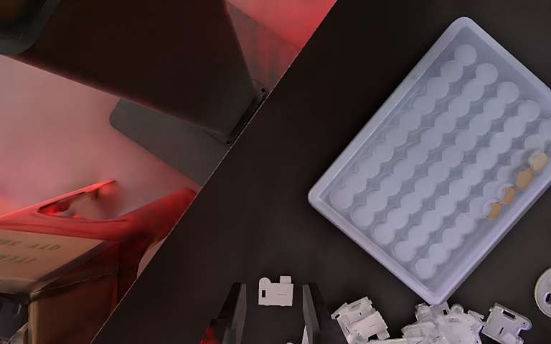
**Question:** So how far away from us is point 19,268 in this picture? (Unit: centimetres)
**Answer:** 38.6 cm

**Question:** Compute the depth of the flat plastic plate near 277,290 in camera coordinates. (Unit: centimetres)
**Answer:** 17.3 cm

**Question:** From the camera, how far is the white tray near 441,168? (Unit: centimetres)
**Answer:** 16.4 cm

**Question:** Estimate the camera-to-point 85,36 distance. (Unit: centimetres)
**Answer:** 19.1 cm

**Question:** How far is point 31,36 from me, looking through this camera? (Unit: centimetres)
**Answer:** 16.2 cm

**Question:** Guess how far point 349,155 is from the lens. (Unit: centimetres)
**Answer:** 16.0 cm

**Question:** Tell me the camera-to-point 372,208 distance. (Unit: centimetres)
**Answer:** 16.5 cm

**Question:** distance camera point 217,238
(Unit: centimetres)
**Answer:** 17.5 cm

